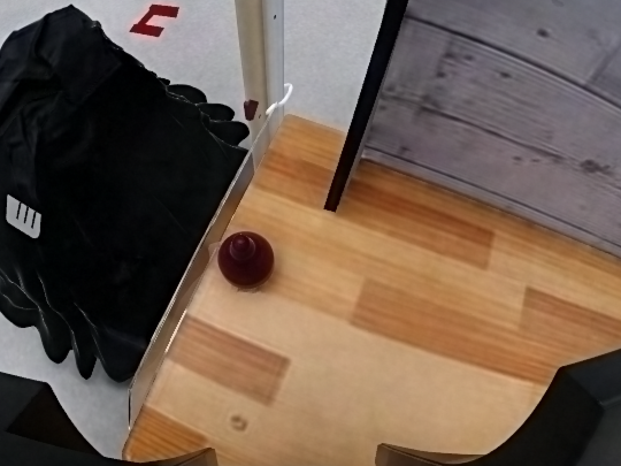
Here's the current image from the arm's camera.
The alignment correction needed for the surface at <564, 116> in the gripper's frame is 13.0 cm to the right and 12.8 cm up.
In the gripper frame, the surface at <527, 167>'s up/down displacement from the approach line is 9.8 cm up.
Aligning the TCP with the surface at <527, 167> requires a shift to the right.
